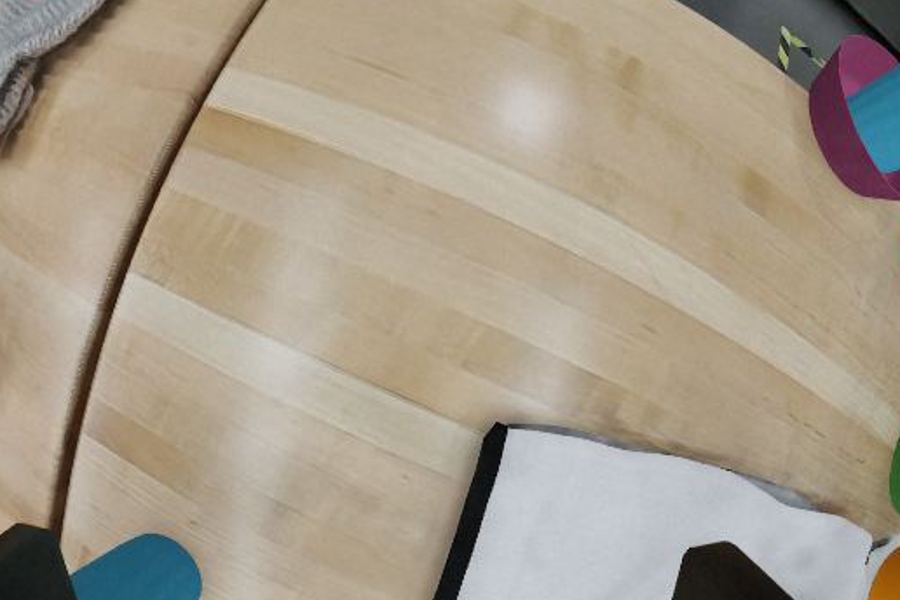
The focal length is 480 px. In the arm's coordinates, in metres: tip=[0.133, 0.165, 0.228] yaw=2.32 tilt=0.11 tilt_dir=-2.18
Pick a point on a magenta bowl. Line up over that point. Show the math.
Magenta bowl: pixel (859, 70)
Where the gripper would land: (406, 397)
Error right in the image ≈ 0.331 m
Error up in the image ≈ 0.232 m
Image right, in the arm's axes = (cos(yaw), sin(yaw)) = (cos(2.32), sin(2.32)) = (-0.681, 0.732)
Image up, in the arm's axes = (-sin(yaw), cos(yaw)) = (-0.732, -0.681)
Move = error right · image right + error up · image up = 0.331 · (-0.681, 0.732) + 0.232 · (-0.732, -0.681) = (-0.395, 0.084) m
New position = tip + move = (0.133, 0.165) + (-0.395, 0.084) = (-0.262, 0.249) m
Distance to move = √((-0.395)² + 0.084²) = 0.404 m
Lined up already (within 0.02 m)? 0.404 ≥ 0.02, so no
